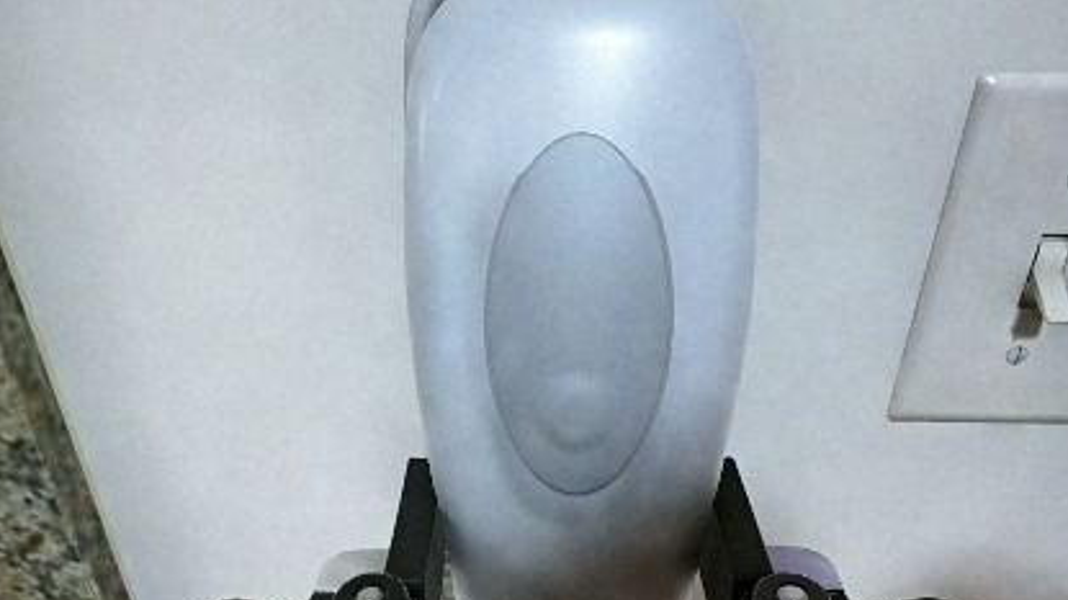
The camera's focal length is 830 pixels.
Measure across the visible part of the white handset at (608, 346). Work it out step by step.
Actual size ≈ 5.3 cm
Edges: (412, 346), (746, 346)
Apparent size = 746 − 412 = 334 px
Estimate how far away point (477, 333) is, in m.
0.13
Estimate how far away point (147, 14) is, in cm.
22.9
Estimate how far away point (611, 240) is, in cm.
11.9
